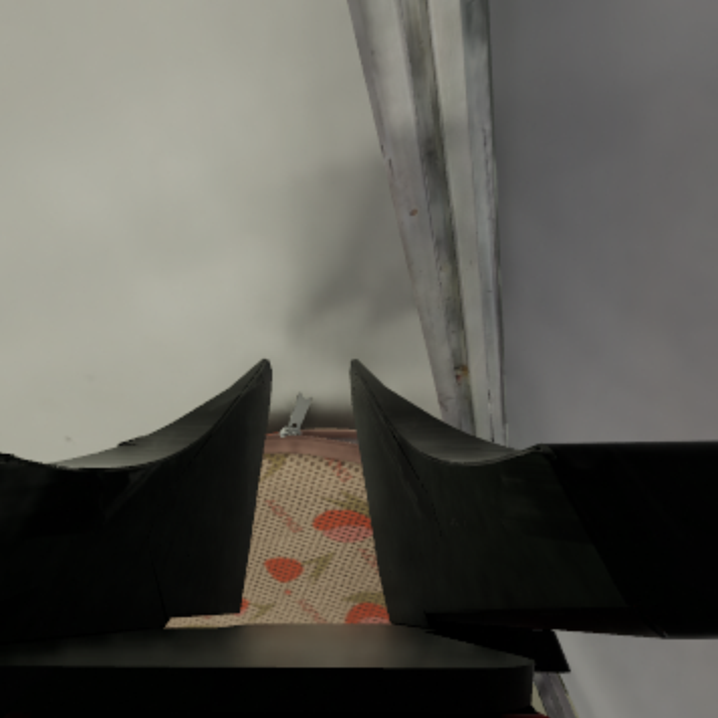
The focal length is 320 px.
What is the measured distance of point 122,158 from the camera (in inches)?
3.52

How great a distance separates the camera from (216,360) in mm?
156

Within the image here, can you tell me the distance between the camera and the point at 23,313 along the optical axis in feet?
0.399

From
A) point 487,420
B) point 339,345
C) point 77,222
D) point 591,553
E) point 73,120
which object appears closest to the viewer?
point 591,553

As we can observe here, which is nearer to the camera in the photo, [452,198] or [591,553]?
[591,553]

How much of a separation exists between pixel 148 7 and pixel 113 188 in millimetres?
57

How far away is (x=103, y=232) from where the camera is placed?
0.105m

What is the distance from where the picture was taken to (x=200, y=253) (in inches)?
4.62

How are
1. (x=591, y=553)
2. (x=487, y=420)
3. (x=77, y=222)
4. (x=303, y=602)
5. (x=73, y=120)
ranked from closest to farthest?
(x=591, y=553) → (x=73, y=120) → (x=77, y=222) → (x=303, y=602) → (x=487, y=420)

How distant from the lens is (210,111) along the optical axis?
0.086m

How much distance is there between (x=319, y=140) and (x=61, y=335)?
153mm

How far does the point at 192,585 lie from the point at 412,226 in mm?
143

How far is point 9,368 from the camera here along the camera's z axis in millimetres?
140

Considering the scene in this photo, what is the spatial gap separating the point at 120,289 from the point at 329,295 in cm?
9.5

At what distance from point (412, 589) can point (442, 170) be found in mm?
146

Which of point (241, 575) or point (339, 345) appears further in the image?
point (339, 345)

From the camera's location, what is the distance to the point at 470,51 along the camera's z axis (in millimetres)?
125

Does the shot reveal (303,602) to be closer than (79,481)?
No

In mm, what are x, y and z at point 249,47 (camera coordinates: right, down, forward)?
(-34, -97, 77)

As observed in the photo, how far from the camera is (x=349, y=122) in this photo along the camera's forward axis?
0.096 metres

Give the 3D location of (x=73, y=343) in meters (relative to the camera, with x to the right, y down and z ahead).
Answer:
(-0.145, -0.009, 0.137)

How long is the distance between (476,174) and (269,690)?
0.193 m

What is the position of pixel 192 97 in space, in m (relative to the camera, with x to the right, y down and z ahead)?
(-0.055, -0.087, 0.082)
